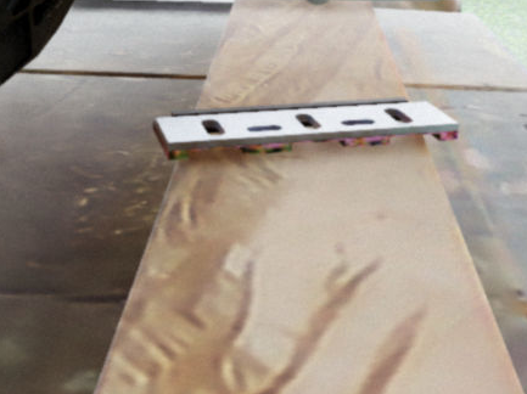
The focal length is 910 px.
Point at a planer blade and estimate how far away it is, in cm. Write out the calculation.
Position in the image: (328, 122)
Opposite edges: (157, 136), (447, 116)
Apparent span = sqrt((447 - 157)^2 + (136 - 116)^2) = 291 px
Real span: about 7.7 cm
Depth = focal length * real span / apparent span = 910 * 7.7 / 291 = 24.1 cm
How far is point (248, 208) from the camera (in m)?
0.194
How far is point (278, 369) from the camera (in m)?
0.139
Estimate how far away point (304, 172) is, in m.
0.214
